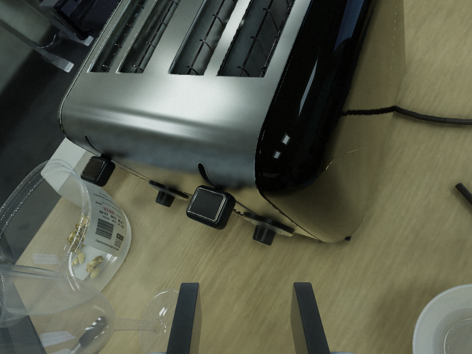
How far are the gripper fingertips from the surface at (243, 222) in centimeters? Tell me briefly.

The surface at (243, 222) sits 24.2 cm from the gripper's fingertips.

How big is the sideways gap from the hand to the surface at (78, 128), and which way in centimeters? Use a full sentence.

The lateral move that lines the hand up with the surface at (78, 128) is 15.0 cm left.

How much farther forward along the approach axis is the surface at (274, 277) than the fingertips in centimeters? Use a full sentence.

Looking down the gripper's axis, the fingertips are behind the surface at (274, 277) by 15.4 cm.

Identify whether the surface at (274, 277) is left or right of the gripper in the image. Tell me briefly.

The surface at (274, 277) lies to the gripper's right.

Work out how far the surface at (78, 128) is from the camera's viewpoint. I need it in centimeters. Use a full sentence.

From the viewpoint of this photo, the surface at (78, 128) is 28.4 cm away.

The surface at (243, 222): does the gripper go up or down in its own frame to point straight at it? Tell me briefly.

Move the gripper down.

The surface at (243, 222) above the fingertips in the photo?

Yes.

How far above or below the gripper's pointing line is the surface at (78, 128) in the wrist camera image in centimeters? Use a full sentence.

Relative to where the jaws point in the wrist view, the surface at (78, 128) is 1.4 cm up.

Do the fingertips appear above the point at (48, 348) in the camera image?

Yes.

